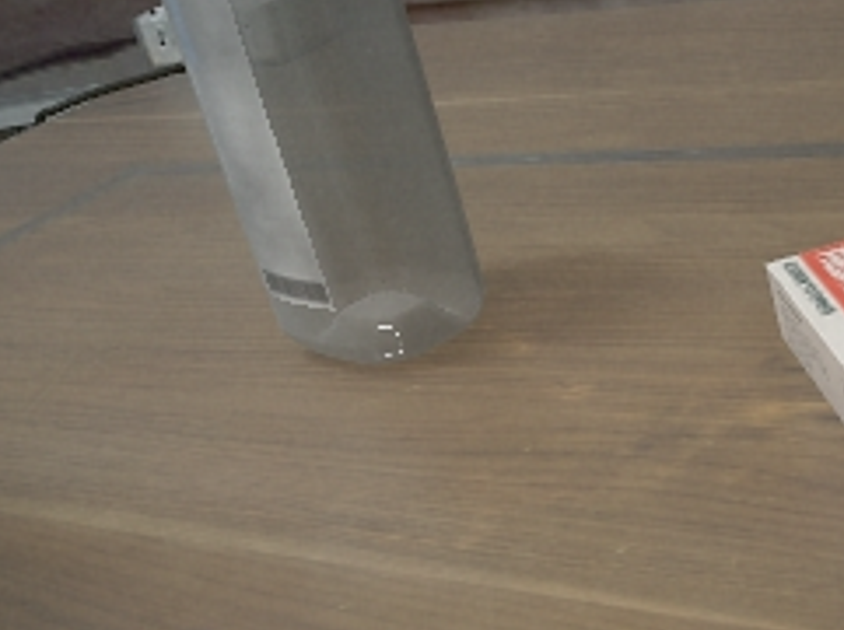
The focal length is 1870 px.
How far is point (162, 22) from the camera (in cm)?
135.5
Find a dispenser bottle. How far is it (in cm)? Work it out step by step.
Position in the image: (365, 208)
Edges: (228, 181), (437, 112)
Apparent span = √((437 − 228)² + (181 − 112)²) = 220 px
True span ≈ 8.9 cm
Depth = focal length × true span ÷ apparent span = 1870 × 8.9 ÷ 220 = 75.7 cm
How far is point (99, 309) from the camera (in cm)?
91.2
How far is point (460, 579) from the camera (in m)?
0.58
